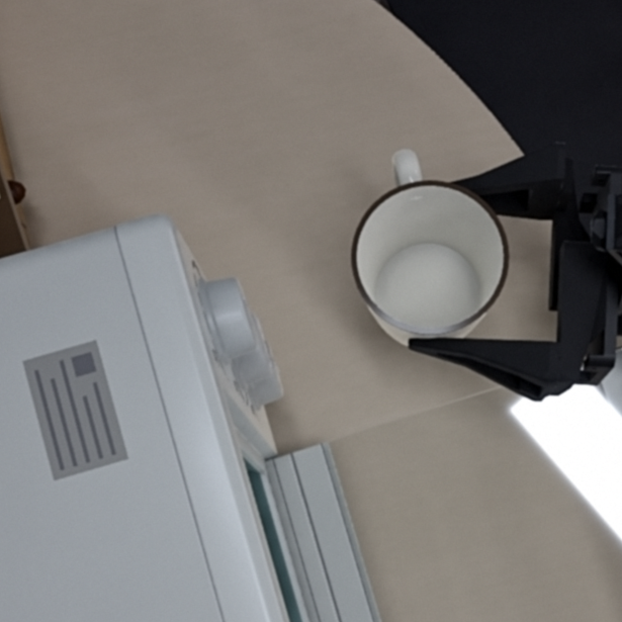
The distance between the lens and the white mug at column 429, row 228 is 64 cm.
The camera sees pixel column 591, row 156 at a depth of 128 cm.
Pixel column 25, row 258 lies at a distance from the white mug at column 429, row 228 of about 25 cm.
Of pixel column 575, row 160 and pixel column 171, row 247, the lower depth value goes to pixel column 171, row 247.
